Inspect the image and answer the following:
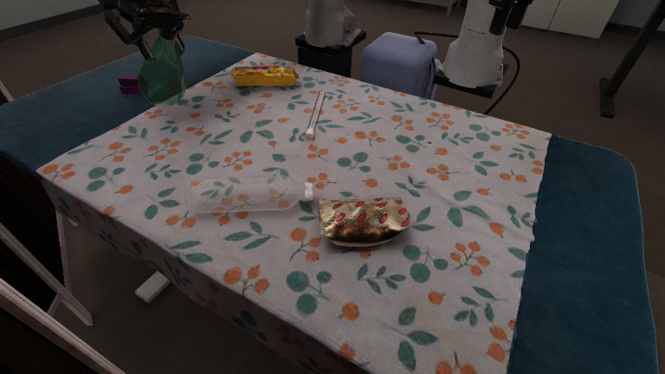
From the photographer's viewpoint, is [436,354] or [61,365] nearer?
[61,365]

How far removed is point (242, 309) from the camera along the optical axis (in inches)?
20.65

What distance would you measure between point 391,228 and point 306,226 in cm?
14.8

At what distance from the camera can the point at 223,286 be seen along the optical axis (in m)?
0.512

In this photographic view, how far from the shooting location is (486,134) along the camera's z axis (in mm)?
810

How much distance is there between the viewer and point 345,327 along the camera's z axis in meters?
0.464

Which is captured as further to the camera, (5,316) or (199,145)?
(199,145)

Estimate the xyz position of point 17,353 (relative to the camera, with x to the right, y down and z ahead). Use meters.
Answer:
(-0.235, 0.125, 0.254)

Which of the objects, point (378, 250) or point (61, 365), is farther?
point (378, 250)

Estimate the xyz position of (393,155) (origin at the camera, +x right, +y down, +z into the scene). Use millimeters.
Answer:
(132, -68, 736)

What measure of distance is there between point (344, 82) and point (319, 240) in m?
0.577

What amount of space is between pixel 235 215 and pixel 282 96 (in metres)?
0.434

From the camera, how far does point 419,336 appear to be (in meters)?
0.457

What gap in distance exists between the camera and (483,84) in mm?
943

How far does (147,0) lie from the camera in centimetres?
65.1

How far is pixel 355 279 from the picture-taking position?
51.8 centimetres

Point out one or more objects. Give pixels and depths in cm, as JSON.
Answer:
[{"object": "clear tube", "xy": [315, 119], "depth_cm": 80.9}, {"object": "gold snack bag", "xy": [339, 221], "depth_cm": 54.6}, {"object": "clear plastic bottle", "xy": [277, 197], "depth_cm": 58.0}, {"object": "yellow snack package", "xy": [276, 74], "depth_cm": 91.4}, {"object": "green spray bottle", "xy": [169, 77], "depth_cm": 70.4}]

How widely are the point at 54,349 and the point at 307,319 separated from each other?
27.4 cm
